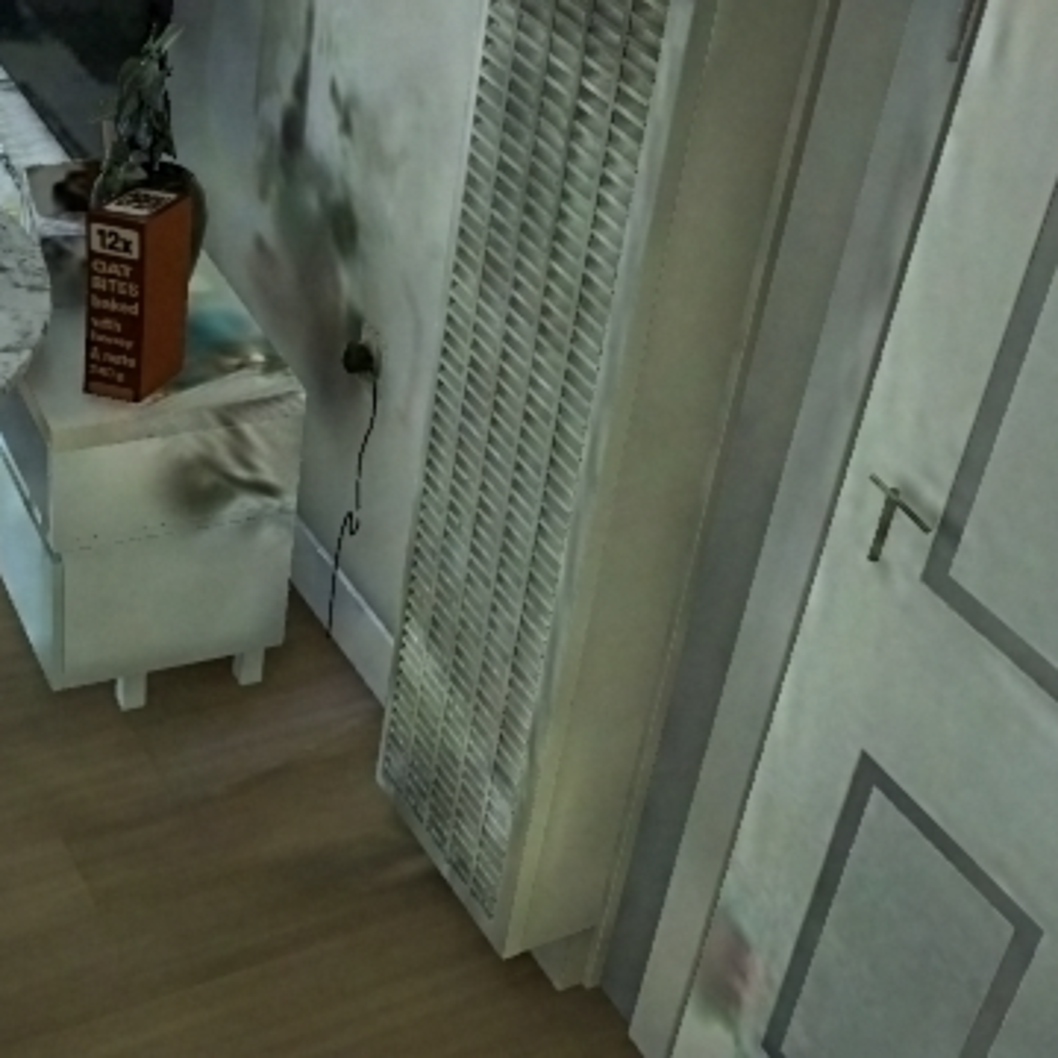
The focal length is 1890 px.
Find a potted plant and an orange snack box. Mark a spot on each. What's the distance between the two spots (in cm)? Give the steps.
Potted plant: at (154, 107), depth ≈ 262.0 cm
Orange snack box: at (136, 324), depth ≈ 273.7 cm
Difference in the image plane ≈ 29.1 cm
Depth difference = 273.7 − 262.0 = 11.7 cm
Straight-line distance = √(difference in the image plane² + depth difference²) = √(29.1² + 11.7²) = 31.4 cm
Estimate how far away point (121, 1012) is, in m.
2.670
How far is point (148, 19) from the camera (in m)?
2.931
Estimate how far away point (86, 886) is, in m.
2.852
